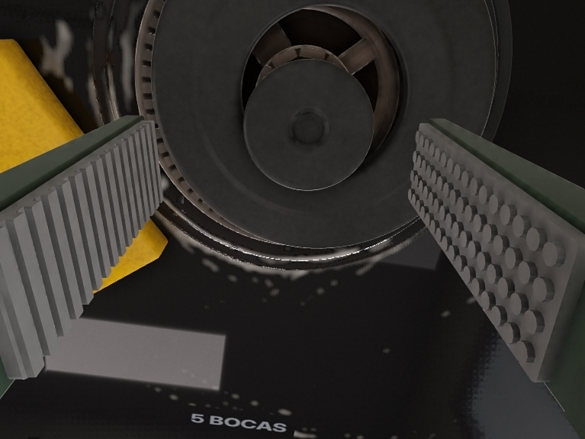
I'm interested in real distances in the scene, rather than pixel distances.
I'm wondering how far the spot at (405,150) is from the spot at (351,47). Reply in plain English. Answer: Around 4.8 cm, point to point.
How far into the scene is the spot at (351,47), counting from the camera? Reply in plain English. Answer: 17.8 cm.
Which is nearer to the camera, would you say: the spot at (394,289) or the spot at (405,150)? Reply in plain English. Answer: Closer: the spot at (405,150)
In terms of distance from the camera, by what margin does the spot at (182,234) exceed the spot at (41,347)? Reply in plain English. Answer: About 17.3 cm further away.
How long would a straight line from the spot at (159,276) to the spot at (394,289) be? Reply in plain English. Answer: Best guess: 13.5 cm.
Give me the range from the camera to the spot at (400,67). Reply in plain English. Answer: 18.2 cm, roughly.
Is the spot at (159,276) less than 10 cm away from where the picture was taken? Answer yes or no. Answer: No.
